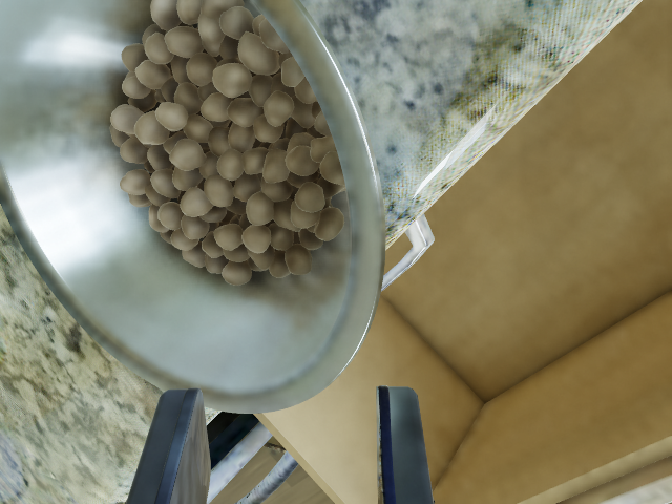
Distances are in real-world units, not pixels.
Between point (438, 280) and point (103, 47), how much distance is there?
578 mm

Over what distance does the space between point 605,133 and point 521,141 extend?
0.247ft

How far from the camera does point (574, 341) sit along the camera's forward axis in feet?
2.24

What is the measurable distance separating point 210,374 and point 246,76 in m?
0.09

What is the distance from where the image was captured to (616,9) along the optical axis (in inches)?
5.85

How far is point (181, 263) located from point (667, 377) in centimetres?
39.0

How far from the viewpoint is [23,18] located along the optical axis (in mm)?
183

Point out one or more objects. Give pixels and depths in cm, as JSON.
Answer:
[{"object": "chickpea", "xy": [226, 158], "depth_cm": 19.1}, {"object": "wooden drawer", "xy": [421, 226], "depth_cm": 31.8}]

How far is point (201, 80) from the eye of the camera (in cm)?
18.9

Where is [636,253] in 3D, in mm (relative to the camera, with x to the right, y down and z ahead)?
(280, 1, 612)

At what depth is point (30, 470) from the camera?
0.42 m

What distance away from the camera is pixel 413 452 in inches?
3.69

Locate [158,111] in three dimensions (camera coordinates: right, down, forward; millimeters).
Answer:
(-51, -40, 190)

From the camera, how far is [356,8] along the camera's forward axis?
0.571ft

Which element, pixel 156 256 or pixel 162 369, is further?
pixel 156 256

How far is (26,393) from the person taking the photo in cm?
37.7

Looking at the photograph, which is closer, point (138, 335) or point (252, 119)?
point (252, 119)

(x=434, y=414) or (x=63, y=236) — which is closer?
(x=63, y=236)
